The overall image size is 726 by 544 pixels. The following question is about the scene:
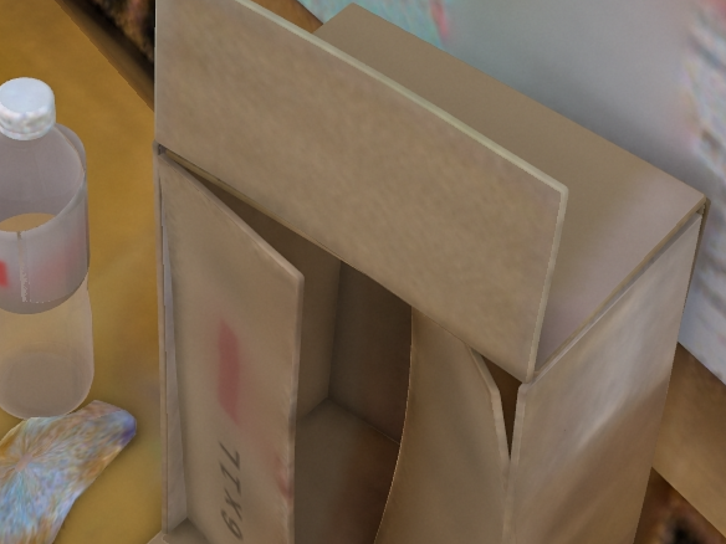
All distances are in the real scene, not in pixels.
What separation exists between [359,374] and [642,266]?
12.63 inches

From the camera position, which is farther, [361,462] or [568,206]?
[361,462]

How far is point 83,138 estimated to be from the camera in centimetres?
141.9

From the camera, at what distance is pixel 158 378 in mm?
1282

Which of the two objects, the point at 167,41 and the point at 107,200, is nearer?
the point at 167,41

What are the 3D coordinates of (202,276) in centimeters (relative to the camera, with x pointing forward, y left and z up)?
(102.0, 7.6, -0.2)

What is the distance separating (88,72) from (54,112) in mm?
356

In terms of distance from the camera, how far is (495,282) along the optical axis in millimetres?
878

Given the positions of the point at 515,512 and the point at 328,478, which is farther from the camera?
the point at 328,478

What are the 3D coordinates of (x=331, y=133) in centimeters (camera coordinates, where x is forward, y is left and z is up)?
(90.0, 1.3, 5.8)

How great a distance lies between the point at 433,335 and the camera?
987 mm

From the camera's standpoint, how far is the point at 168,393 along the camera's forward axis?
3.646ft

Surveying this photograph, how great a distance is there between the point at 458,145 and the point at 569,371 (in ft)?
0.442

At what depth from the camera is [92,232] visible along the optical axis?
136.0cm

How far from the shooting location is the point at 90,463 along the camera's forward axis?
4.044 ft

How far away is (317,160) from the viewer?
3.007 ft

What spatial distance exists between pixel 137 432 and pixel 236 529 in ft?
0.459
